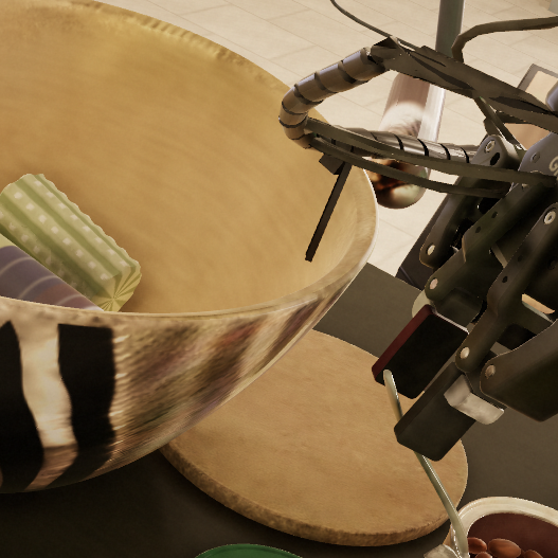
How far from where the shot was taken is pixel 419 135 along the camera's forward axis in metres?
1.17

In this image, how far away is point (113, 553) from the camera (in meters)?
0.56

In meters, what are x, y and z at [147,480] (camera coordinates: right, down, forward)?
(-0.063, 0.096, 0.614)

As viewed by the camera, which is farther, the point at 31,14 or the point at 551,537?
the point at 31,14

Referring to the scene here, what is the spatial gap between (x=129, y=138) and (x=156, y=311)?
0.10 m

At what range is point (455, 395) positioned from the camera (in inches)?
18.17

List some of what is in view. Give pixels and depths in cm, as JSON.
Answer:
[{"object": "spoon", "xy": [457, 529], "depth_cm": 53.1}]

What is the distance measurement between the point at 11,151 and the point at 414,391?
28.8 centimetres

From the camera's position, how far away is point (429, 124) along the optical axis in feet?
3.97

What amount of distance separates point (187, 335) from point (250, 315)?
0.03m

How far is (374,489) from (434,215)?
2.479ft

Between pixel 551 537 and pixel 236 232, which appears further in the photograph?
pixel 236 232

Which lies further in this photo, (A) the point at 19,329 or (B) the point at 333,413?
(B) the point at 333,413

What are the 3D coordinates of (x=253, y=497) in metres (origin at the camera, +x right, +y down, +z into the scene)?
(-0.012, 0.104, 0.613)

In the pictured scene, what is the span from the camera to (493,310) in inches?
17.91

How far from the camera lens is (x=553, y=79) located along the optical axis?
1.49m

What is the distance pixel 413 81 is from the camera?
1.29 metres

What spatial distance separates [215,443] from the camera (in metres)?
0.64
